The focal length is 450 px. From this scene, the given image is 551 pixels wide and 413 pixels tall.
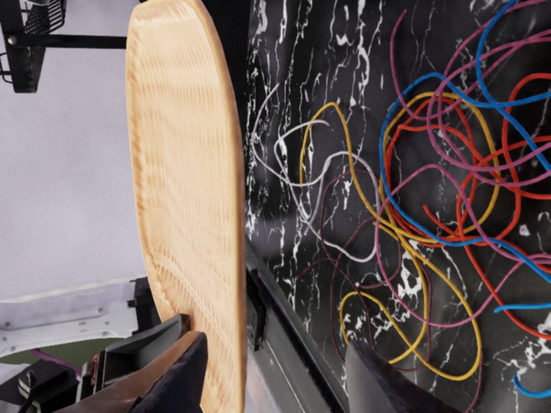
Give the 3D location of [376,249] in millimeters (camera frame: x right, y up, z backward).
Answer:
(72, -31, -324)

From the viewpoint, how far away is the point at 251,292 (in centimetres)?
61.7

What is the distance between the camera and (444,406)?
0.090 meters

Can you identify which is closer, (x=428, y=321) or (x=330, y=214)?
(x=428, y=321)

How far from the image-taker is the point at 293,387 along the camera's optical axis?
0.552 meters

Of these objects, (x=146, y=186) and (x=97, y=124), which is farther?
(x=97, y=124)

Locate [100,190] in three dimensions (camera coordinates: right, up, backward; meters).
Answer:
(-0.335, 0.031, -0.860)

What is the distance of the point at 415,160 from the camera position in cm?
30.1

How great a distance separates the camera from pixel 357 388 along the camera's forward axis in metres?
0.126

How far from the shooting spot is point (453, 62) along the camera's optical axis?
25.3cm

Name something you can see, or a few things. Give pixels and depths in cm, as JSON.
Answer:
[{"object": "blue cable", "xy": [478, 64], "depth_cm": 23.1}, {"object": "black rack", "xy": [26, 61], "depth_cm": 42.4}, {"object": "red cable", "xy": [504, 146], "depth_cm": 22.1}, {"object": "pink cable", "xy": [430, 105], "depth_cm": 23.8}, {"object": "light tan basket", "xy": [192, 250], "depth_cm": 26.0}, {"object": "white cable", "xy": [287, 181], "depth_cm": 47.1}]

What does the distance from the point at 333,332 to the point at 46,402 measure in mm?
246

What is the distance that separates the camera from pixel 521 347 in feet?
0.808

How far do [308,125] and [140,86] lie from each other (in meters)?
0.173

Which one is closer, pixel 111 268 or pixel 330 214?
pixel 330 214

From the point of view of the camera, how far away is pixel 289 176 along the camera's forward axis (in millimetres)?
484

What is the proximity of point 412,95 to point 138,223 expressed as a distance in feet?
0.705

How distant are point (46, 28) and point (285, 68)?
23.8 centimetres
